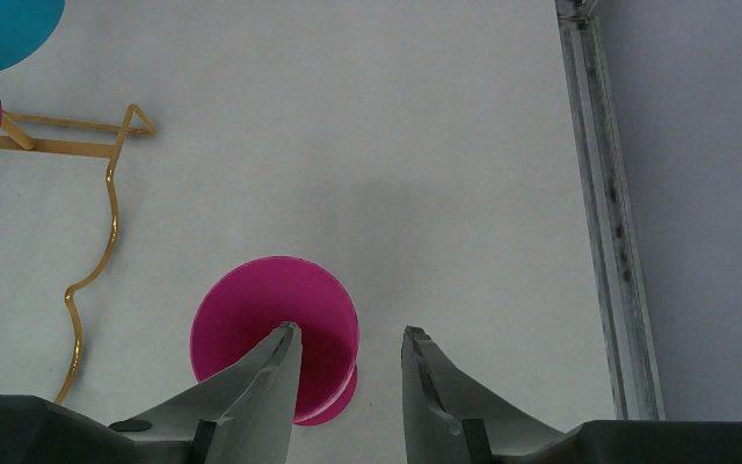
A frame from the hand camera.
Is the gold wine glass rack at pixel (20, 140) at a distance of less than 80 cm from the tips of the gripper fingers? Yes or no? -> Yes.
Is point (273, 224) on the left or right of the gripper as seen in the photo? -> Left, judging by the image.
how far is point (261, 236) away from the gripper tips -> Roughly 32.6 cm.
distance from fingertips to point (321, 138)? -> Close to 37.0 cm.
